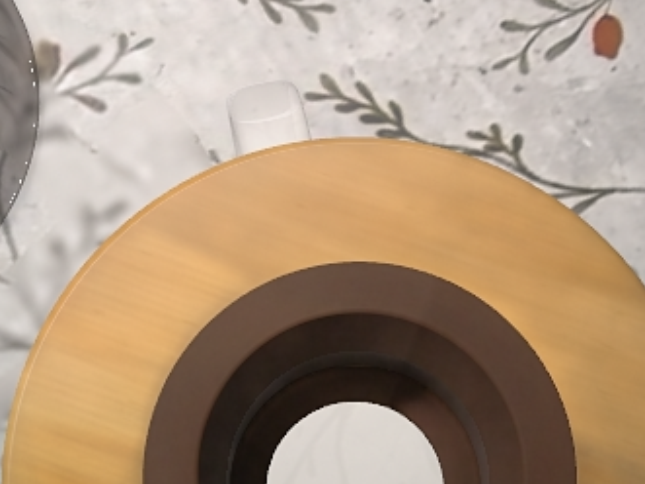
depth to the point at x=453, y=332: 188 mm
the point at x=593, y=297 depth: 190 mm
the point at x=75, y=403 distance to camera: 184 mm
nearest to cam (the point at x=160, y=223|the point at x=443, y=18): the point at x=160, y=223
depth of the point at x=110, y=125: 306 mm
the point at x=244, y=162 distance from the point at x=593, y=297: 55 mm
